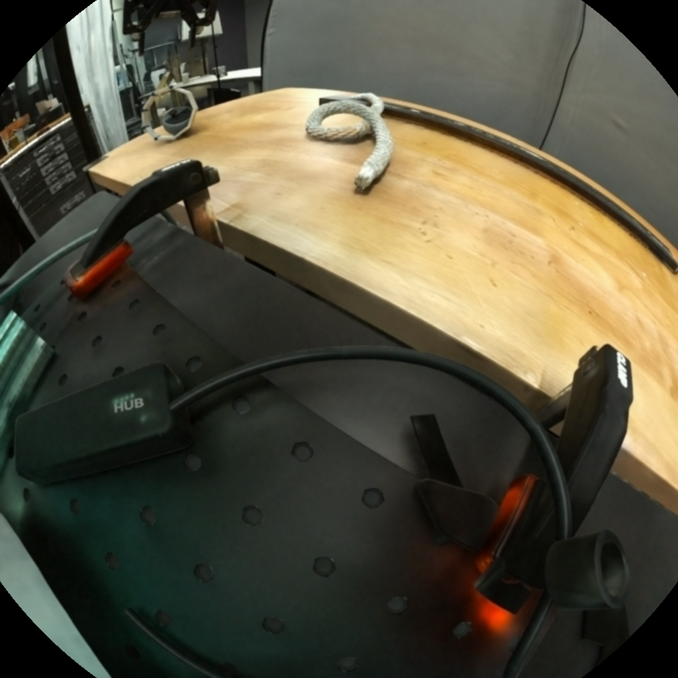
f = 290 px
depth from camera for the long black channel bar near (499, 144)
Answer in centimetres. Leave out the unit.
29.9
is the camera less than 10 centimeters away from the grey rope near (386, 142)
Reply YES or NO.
NO.
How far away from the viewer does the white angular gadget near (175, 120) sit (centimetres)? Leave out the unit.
29.8
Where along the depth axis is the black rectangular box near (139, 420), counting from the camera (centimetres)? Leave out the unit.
6.9
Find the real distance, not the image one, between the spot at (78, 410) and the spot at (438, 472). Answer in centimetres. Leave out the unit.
11.9
